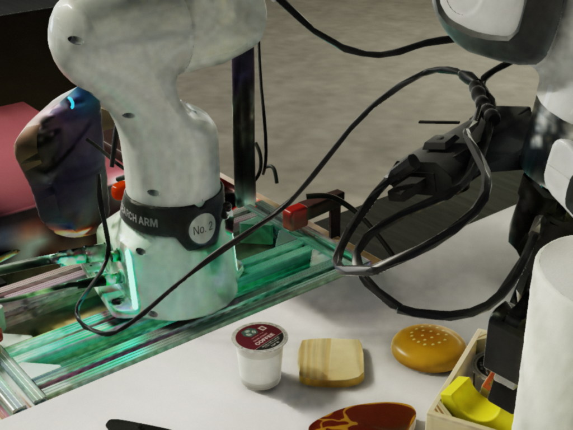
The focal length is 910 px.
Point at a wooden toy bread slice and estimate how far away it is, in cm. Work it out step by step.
Position in the image: (345, 363)
Edge pixels: (297, 362), (364, 362)
Span in the image = 364 - 297 = 67 px
Actual span ~ 6.1 cm
Distance = focal length * actual span / span in the image = 910 * 6.1 / 67 = 82.9 cm
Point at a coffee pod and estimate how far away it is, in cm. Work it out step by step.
Position in the image: (267, 336)
Edge pixels: (259, 322), (259, 390)
Span in the image = 390 - 322 = 68 px
Actual span ~ 6.1 cm
Distance = focal length * actual span / span in the image = 910 * 6.1 / 68 = 81.6 cm
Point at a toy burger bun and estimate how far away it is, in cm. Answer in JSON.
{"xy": [433, 345], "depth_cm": 84.3}
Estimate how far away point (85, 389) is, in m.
0.81
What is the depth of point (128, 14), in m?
0.90
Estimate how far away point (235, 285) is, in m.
1.12
